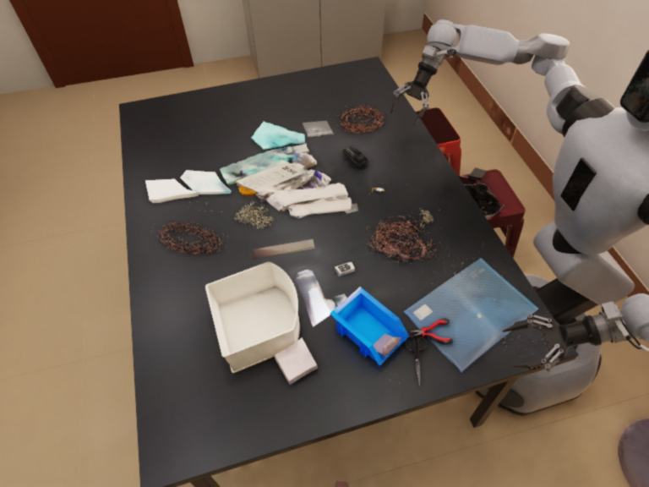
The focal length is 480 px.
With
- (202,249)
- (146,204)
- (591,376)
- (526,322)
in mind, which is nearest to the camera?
(526,322)

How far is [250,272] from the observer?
140.4cm

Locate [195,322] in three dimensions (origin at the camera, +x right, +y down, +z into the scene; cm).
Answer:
(-38.3, 23.5, 142.3)

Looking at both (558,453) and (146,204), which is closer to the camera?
(146,204)

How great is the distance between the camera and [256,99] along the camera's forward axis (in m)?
2.10

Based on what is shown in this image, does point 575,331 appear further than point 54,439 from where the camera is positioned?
No

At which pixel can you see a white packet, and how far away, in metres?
(171, 186), 1.747 metres

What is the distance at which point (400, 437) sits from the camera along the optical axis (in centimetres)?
193.8

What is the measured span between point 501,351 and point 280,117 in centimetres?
127.0

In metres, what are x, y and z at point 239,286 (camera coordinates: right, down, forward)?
(-0.253, 0.127, 1.428)

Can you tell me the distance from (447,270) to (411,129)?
699 millimetres

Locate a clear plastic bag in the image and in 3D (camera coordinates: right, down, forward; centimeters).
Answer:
(311, 128), at (-5.4, -46.8, 195.7)

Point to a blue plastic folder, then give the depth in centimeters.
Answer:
[488, 318], 140.8 centimeters

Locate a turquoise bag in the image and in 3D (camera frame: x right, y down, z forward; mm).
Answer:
(280,136), at (-179, -430, 1927)

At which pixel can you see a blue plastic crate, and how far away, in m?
(368, 313), 1.427 m

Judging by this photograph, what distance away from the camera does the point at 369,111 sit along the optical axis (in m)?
2.03

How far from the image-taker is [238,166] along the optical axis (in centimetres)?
181.5

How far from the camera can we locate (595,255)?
1.43 metres

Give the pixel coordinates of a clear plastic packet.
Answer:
(313, 290)

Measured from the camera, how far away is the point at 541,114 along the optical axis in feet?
8.79

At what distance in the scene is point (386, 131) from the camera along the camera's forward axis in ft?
6.39

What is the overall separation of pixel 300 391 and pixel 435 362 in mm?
383

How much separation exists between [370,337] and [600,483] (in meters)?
1.21
